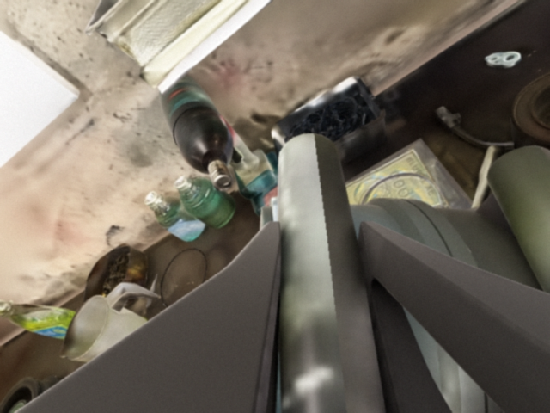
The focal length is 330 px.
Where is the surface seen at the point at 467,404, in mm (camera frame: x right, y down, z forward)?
(44, 45, 76)

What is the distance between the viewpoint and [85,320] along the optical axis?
20.16 inches

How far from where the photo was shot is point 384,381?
6.6 cm

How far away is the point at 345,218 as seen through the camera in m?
0.082

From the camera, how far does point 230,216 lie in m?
0.550

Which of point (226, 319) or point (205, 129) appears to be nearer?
point (226, 319)

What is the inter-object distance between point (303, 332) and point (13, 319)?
2.125 ft

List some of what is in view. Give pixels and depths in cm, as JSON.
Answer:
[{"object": "green bottle", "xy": [212, 206], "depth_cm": 52.1}]

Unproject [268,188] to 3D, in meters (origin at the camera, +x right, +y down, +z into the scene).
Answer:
(-0.010, -0.028, 0.498)

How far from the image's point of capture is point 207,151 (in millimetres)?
314

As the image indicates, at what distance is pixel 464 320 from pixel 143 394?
0.036m

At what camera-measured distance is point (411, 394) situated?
6.1 cm

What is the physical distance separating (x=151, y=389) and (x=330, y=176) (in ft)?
0.238

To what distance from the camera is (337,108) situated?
0.499m

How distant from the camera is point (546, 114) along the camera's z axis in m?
0.355

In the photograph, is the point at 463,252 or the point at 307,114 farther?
the point at 307,114

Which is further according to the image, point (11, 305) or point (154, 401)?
point (11, 305)

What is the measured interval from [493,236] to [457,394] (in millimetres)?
52
